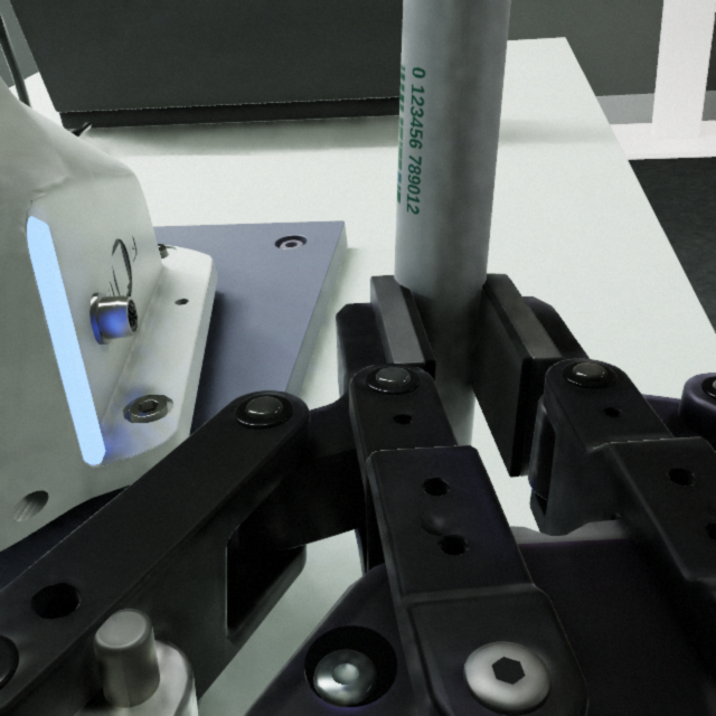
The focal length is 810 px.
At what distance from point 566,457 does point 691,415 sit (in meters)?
0.020

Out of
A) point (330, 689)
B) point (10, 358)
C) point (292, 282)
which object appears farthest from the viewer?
point (292, 282)

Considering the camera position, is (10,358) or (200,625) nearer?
(200,625)

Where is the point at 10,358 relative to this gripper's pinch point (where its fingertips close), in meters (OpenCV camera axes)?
(-0.109, 0.007, 0.061)

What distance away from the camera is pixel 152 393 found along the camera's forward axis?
27.9 centimetres

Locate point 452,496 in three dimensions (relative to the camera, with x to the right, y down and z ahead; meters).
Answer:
(0.010, 0.014, 0.084)

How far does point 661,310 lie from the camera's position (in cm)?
37.2

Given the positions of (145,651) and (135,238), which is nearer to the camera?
(145,651)

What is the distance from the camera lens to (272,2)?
60.9 cm

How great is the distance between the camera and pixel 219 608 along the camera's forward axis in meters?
0.097

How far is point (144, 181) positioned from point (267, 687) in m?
0.549

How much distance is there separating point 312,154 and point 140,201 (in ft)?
0.940

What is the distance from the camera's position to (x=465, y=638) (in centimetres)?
6.4

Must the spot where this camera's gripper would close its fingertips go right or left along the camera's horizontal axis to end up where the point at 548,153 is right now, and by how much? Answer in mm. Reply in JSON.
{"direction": "right", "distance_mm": 117}

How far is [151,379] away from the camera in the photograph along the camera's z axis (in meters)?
0.287

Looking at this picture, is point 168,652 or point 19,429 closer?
point 168,652

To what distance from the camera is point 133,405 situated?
0.272 metres

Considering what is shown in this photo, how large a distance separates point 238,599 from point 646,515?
0.174ft

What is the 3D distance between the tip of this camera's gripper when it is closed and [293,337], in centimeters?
19.3

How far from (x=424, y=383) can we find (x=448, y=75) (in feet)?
0.160

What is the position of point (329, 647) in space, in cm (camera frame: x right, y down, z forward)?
(-0.3, 2.7, 7.5)

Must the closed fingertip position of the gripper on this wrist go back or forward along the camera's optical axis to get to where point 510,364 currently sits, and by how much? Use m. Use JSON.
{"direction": "back", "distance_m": 0.030}

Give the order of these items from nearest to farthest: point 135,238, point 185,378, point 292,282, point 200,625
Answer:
1. point 200,625
2. point 185,378
3. point 135,238
4. point 292,282

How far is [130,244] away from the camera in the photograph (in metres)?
0.316

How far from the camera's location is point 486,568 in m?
0.074

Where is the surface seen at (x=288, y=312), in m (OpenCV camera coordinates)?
(-0.032, -0.020, 0.367)

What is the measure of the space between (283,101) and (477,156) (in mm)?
570
